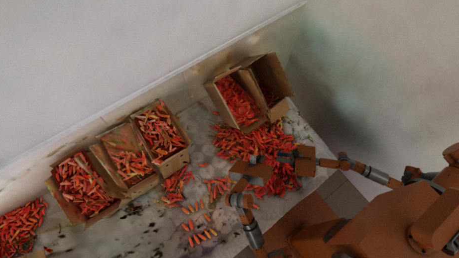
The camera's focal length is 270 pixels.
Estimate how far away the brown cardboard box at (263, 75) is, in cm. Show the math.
Real size ≈ 35.5 cm
Endpoints: (249, 56), (289, 108)
Apparent size = √((289 − 249)² + (108 − 56)²) = 66 px
Depth = focal length × real size / apparent size = 270 × 35.5 / 66 = 145.2 cm
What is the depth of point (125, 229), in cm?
122.8
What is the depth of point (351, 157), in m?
1.898
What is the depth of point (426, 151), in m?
1.318
